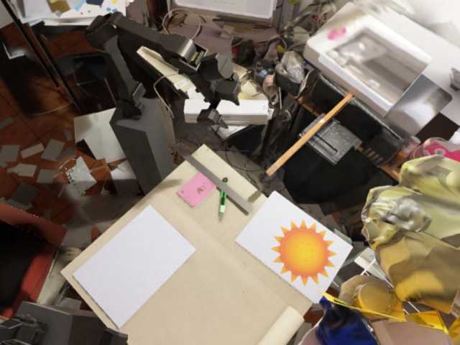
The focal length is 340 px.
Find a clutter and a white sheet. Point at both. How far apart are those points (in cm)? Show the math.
Clutter: at (258, 38), depth: about 154.9 cm
White sheet: at (120, 268), depth: about 103.0 cm
Gap in the image plane: about 100.8 cm
Depth gap = 154.9 - 103.0 = 51.9 cm
Distance = sqrt(gap in the image plane^2 + depth gap^2) = sqrt(100.8^2 + 51.9^2) = 113.4 cm
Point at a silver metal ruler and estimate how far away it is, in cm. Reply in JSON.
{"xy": [244, 205], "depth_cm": 112.1}
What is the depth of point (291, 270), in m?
1.05
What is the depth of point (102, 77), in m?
2.33
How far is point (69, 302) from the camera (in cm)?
173.3
